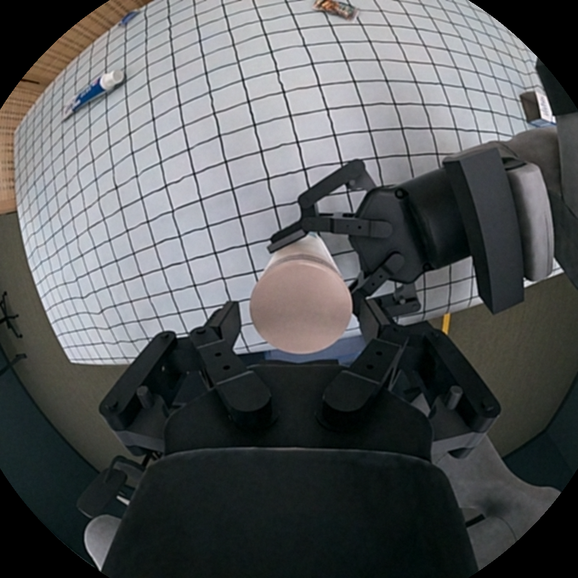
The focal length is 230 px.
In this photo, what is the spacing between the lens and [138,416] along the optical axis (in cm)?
6.2

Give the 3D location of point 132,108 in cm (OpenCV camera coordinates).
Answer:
(-24.5, -28.2, 23.0)

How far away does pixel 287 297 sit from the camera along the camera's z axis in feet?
0.449

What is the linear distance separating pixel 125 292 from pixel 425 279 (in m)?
0.486

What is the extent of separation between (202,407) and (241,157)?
0.285 meters

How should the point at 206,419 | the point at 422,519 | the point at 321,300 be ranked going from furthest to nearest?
1. the point at 321,300
2. the point at 206,419
3. the point at 422,519

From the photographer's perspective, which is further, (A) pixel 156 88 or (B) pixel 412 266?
(A) pixel 156 88

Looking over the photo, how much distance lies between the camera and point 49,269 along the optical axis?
1.106 ft

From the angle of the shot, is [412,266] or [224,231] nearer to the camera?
[412,266]

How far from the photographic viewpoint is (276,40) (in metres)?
0.191

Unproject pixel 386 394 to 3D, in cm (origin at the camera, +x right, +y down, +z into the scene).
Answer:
(3.2, 3.4, 6.6)

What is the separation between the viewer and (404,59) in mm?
188

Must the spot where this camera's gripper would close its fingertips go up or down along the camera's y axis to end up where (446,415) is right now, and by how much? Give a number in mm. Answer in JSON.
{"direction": "down", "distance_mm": 28}

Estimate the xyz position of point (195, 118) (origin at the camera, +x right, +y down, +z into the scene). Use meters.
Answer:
(-0.127, -0.231, 0.241)

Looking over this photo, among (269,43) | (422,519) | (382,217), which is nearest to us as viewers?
(422,519)

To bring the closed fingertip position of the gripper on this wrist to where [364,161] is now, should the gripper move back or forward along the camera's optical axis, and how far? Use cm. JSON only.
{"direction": "forward", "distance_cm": 10.0}

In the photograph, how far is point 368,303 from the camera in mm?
134

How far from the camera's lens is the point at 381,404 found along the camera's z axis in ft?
0.204

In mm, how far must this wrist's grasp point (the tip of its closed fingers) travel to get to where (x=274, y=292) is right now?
27

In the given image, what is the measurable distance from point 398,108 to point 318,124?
0.374 ft

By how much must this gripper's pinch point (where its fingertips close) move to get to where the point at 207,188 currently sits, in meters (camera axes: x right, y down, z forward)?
(-0.115, -0.147, 0.124)

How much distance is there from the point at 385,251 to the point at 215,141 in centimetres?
25.1

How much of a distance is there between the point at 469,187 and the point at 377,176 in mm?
205

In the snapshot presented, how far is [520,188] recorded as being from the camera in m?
0.065

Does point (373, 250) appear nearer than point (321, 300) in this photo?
No

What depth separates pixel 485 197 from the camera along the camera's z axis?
79 mm

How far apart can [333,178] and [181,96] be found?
0.276m
